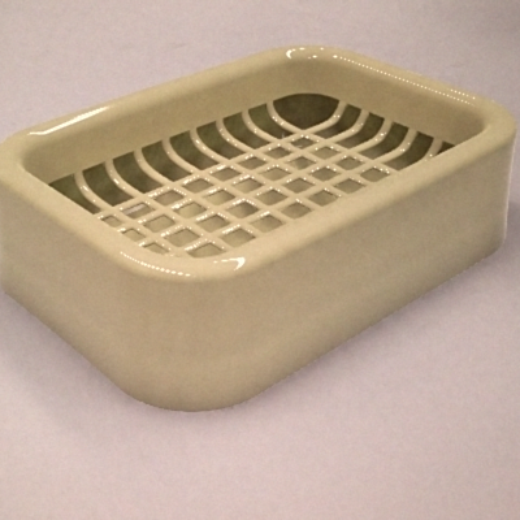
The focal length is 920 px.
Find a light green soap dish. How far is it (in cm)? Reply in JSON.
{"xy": [416, 221], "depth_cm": 21.1}
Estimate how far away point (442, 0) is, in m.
0.426
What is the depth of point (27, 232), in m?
0.208
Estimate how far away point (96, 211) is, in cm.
25.5
